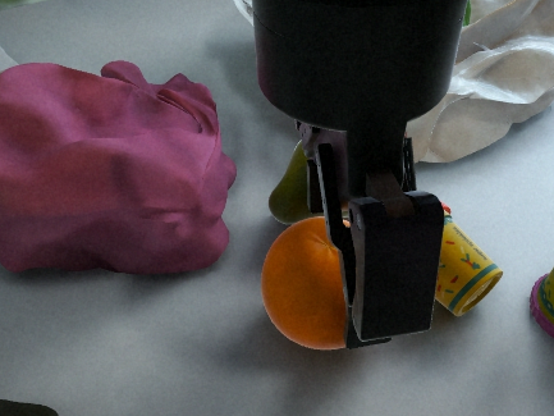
Operator: Work out how far the point at (447,352) is from the camera's viewpoint.
a) 29.6 centimetres b) 18.8 centimetres
Robot: a
Operator: What depth does the camera see the point at (445,339) at?
a) 17.3 centimetres b) 93.0 centimetres c) 53.0 centimetres d) 30.2 centimetres
Robot: d
Operator: What's the distance from my viewpoint to the point at (504,295)?
a) 18.9 centimetres b) 32.4 centimetres c) 6.4 centimetres d) 11.0 centimetres
Robot: b
Operator: Please compare the point at (287,4) and the point at (323,355) and say which is nearer to the camera.
a) the point at (287,4) b) the point at (323,355)
Robot: a
Operator: Okay, the point at (141,188) versus the point at (51,4): which one's closer to the camera?
a) the point at (141,188) b) the point at (51,4)
Robot: a
Operator: how far the point at (323,355) from the point at (447,352)
a) 6.9 centimetres b) 1.6 centimetres c) 3.3 centimetres
Robot: a
